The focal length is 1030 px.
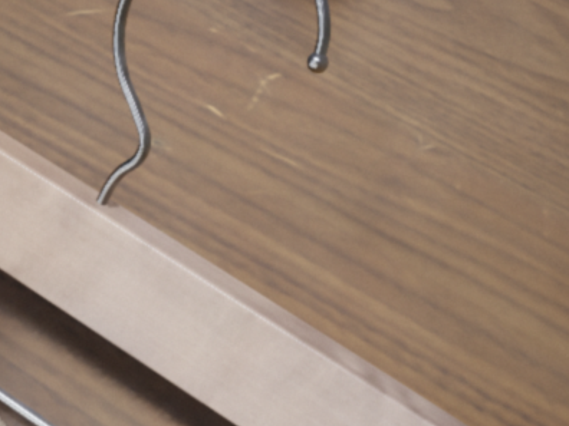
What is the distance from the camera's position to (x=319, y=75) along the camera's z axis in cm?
37.3

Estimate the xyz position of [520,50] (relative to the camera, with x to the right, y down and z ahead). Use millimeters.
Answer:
(87, -60, 385)

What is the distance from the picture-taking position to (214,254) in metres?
0.33

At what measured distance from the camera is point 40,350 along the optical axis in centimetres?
31.2

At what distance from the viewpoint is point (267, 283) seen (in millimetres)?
330

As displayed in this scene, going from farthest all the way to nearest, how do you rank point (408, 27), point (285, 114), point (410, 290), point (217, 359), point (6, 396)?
point (408, 27), point (285, 114), point (410, 290), point (6, 396), point (217, 359)

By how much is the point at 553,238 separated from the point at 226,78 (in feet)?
0.41

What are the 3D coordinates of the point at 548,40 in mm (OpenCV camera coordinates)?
(98, -64, 389)

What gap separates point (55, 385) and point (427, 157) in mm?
147

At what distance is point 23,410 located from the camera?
0.26 meters

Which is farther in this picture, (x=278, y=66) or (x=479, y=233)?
(x=278, y=66)

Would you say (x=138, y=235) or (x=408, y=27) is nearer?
(x=138, y=235)

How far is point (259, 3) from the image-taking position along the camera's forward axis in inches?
15.25

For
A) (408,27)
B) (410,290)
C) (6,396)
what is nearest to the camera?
(6,396)

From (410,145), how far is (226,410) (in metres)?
0.15

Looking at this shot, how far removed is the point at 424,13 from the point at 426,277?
0.364ft

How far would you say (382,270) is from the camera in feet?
1.10

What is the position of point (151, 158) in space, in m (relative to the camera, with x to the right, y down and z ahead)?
(-0.045, -0.019, 0.350)

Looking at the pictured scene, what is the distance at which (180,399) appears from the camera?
1.010 feet

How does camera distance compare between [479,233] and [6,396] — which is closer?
[6,396]

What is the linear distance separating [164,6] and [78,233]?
16.5 centimetres

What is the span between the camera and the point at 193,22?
14.98 inches

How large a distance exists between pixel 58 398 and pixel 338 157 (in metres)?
0.12
